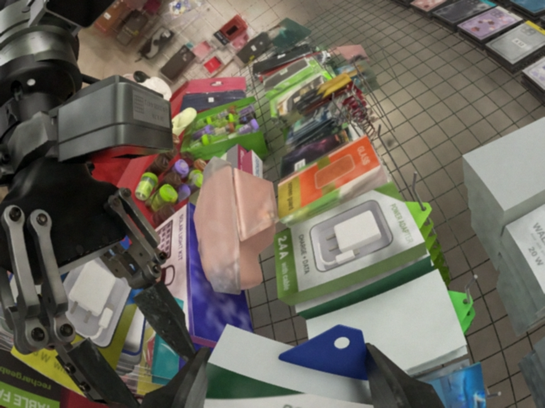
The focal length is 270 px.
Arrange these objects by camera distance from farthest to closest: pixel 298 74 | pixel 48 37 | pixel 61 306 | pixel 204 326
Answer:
1. pixel 298 74
2. pixel 204 326
3. pixel 48 37
4. pixel 61 306

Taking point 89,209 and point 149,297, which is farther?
point 149,297

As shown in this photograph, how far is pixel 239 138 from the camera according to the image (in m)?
0.79

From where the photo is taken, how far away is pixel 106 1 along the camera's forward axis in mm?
106

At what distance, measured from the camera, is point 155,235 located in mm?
154

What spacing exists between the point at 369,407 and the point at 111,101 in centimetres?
14.8

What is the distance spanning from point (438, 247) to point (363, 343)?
275mm

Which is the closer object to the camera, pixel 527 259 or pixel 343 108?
pixel 527 259

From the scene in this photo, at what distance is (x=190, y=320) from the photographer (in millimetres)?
337

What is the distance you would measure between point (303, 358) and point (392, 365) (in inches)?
1.40

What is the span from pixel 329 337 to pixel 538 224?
0.866ft

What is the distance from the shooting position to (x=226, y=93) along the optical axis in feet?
3.36

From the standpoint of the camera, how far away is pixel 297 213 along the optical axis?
1.318 feet

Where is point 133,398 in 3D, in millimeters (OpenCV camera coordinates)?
(-61, 85, 84)

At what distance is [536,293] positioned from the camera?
0.502ft

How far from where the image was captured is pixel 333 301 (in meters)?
0.28

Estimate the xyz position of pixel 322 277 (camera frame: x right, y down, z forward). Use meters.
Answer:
(0.050, 0.074, 0.261)
